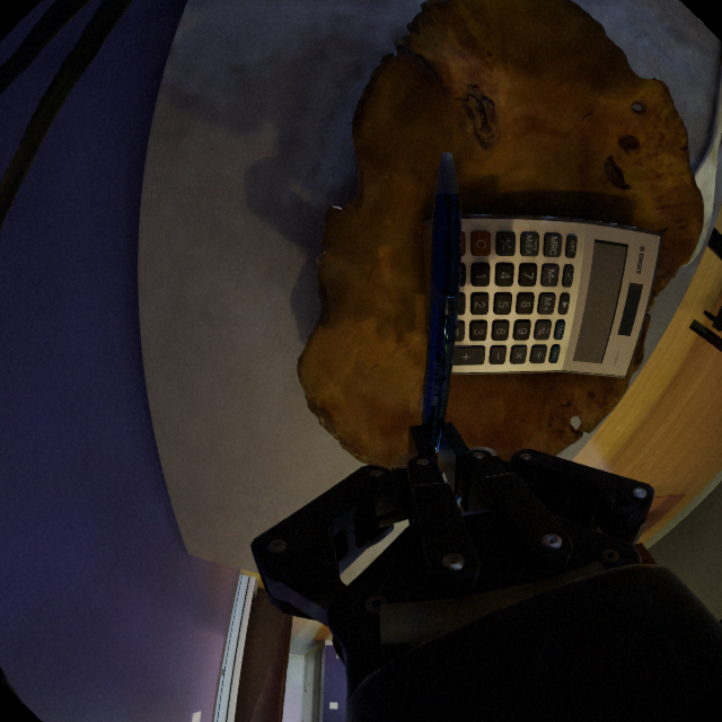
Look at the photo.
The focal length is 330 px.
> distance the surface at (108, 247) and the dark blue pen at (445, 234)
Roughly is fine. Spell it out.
Twenty-two centimetres.
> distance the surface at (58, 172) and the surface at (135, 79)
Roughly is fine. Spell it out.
Eight centimetres.
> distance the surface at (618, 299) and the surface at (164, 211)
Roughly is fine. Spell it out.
Twenty-nine centimetres.
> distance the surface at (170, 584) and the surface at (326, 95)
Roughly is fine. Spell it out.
Sixty-one centimetres.
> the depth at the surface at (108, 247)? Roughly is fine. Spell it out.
Seventeen centimetres.
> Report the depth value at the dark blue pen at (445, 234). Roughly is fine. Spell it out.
Ten centimetres.
